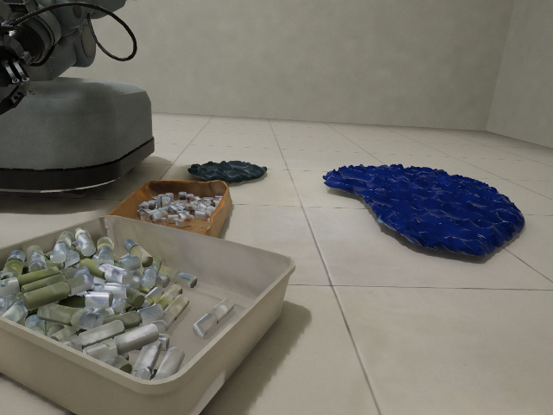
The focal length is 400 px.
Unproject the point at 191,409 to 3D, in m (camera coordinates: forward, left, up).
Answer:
(0.374, 0.079, -0.188)

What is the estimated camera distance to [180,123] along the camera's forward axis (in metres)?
2.442

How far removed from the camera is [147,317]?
0.490 meters

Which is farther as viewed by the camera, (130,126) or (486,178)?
(486,178)

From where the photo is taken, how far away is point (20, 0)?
63.2 centimetres

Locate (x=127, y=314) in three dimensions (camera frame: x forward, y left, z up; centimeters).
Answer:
(48.3, 17.9, -12.8)

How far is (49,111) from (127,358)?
0.606 m

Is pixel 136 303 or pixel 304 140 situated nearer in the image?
pixel 136 303

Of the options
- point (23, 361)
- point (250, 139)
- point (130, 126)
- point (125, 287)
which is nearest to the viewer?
point (23, 361)

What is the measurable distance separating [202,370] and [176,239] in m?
0.305

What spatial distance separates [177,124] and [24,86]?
6.091 ft

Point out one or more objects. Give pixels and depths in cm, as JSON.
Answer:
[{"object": "bottle", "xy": [62, 252], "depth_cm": 54.8}, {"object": "dark rag", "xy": [244, 173], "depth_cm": 123.2}, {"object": "crumpled blue sheet", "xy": [458, 208], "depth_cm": 98.4}]

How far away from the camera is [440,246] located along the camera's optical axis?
0.791 m

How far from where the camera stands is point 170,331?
1.707 feet

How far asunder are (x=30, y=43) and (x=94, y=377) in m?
0.554

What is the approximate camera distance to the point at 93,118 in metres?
0.886

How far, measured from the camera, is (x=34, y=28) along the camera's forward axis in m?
0.653

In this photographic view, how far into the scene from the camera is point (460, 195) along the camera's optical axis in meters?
1.118
